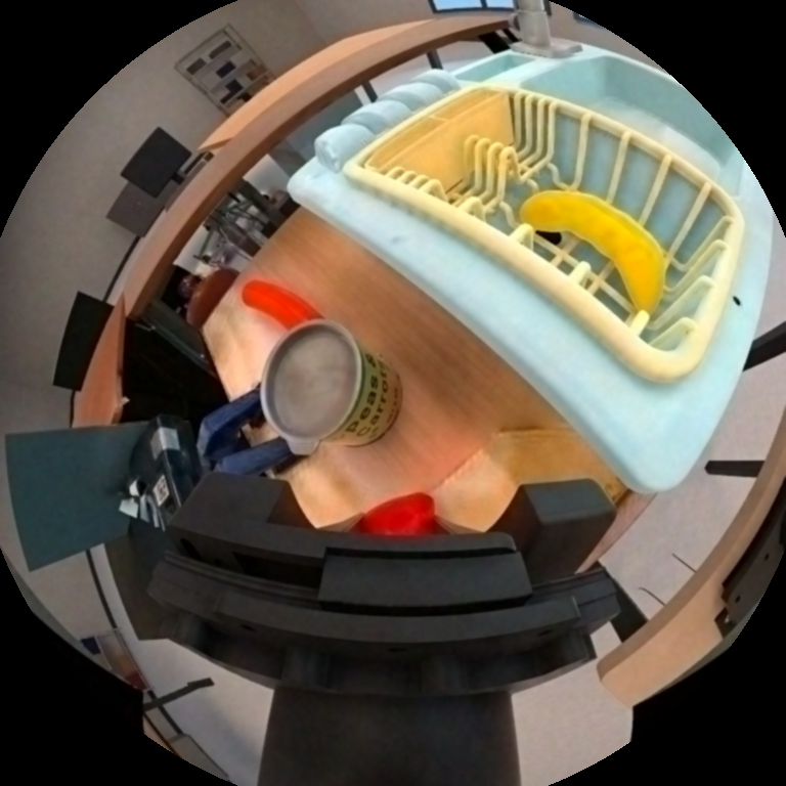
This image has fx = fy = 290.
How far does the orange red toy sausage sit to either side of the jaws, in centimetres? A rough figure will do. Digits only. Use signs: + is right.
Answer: -11
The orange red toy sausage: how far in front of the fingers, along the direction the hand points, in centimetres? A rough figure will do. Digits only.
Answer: 12
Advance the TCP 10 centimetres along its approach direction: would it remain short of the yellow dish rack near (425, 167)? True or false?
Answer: False.
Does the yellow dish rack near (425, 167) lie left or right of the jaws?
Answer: right
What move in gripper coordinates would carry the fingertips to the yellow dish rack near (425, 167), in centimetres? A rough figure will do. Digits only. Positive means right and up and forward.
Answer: 1, 19, 6
